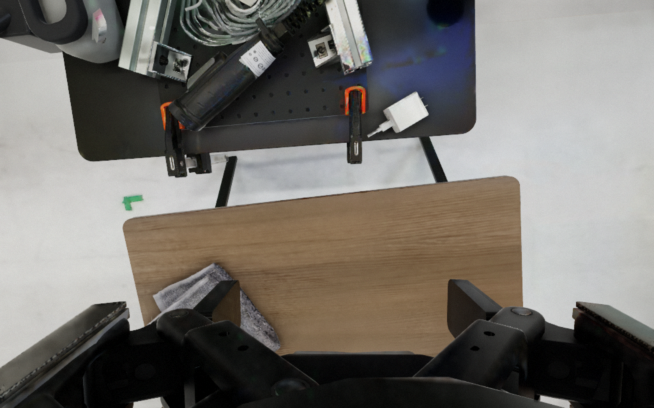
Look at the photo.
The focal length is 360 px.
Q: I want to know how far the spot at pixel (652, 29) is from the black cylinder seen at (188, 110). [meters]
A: 1.45 meters
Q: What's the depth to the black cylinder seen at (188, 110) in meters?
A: 0.49 meters
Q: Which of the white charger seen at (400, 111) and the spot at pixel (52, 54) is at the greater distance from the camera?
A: the spot at pixel (52, 54)
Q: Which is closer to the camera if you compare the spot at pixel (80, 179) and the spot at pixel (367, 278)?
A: the spot at pixel (367, 278)
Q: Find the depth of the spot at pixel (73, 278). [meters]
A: 1.37 meters
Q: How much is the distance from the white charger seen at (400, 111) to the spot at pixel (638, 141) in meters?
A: 1.18 meters
